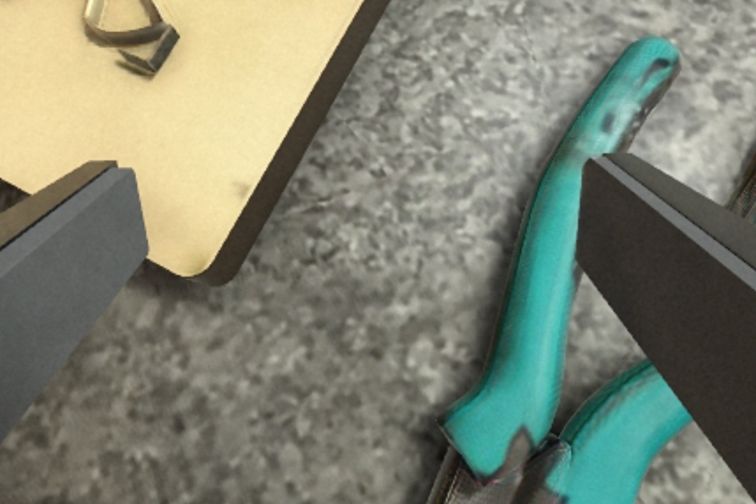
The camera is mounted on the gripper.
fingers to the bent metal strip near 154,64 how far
Roughly 3.2 in

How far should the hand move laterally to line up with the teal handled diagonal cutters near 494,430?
1.1 in right

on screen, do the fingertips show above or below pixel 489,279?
Above

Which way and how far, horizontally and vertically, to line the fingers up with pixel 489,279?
1.3 in right, 1.6 in down

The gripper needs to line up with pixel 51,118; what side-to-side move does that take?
3.1 in left

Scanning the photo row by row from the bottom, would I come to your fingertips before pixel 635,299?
No

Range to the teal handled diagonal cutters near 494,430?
Roughly 4.3 in

